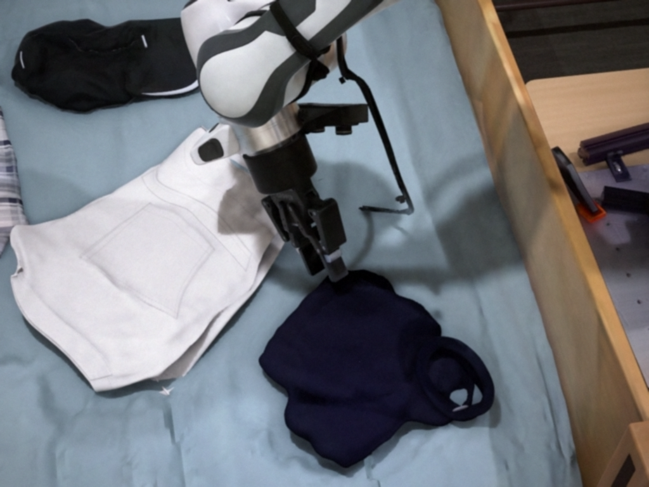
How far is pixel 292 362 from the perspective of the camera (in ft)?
4.474

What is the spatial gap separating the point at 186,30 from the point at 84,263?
31.4cm

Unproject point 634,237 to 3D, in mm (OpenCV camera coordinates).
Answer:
(392, -8, 1529)

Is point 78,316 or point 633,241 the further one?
point 633,241

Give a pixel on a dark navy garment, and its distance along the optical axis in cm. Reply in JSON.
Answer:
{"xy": [352, 409], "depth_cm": 133.2}

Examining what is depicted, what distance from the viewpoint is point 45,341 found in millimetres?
1403

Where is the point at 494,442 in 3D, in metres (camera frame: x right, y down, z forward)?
(0.191, 0.224, 1.354)

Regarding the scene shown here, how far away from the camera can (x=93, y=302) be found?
1.401 metres

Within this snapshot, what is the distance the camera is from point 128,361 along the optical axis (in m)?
1.360

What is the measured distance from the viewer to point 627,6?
9.834 ft

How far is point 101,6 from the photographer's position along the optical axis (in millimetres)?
1751

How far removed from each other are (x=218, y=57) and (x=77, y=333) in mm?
388

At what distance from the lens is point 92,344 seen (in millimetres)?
1369

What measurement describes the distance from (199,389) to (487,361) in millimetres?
332

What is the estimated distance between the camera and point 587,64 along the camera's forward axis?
2.864m

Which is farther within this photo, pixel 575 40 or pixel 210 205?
pixel 575 40

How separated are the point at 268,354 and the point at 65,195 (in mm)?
364

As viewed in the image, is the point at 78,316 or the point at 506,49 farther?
the point at 506,49

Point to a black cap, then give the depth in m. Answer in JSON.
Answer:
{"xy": [123, 60], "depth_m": 1.619}
